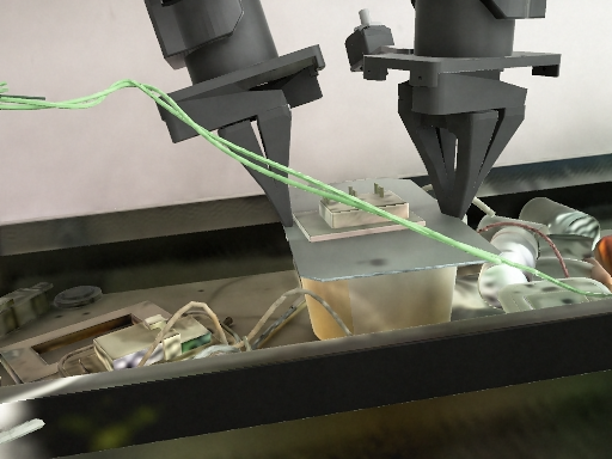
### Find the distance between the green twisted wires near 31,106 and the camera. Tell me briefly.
Looks like 320 millimetres.

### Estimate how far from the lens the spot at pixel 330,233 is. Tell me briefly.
Approximately 390 millimetres.

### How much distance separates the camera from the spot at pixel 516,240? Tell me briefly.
Around 500 millimetres.

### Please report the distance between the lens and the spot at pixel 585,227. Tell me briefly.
Close to 546 millimetres.

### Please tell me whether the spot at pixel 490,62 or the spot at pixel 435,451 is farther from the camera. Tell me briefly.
I'd go with the spot at pixel 490,62.

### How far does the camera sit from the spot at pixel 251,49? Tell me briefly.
About 391 millimetres.

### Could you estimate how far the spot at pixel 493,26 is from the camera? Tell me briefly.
I'd say 361 millimetres.

